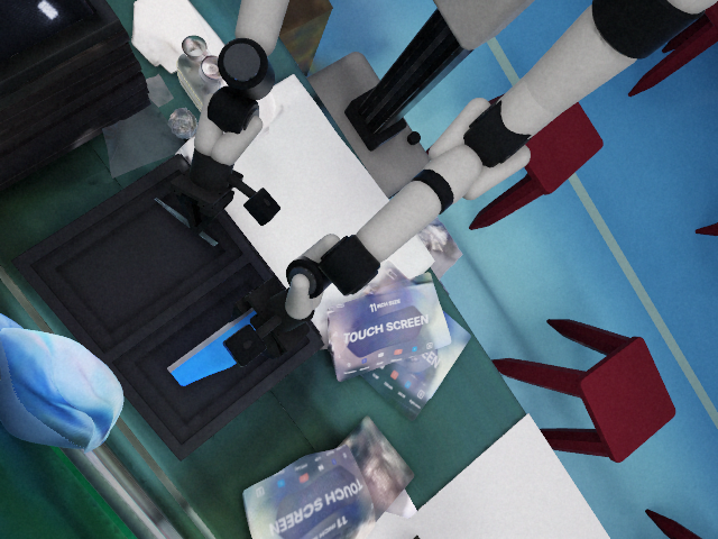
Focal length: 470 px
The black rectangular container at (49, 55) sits 57.4 cm from the camera.
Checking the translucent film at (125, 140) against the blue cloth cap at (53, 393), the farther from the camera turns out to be the translucent film.
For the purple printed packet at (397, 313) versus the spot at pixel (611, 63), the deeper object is the purple printed packet at (397, 313).
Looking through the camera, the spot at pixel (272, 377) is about 79.5 cm away.
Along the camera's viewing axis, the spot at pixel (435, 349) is 96.8 cm out.
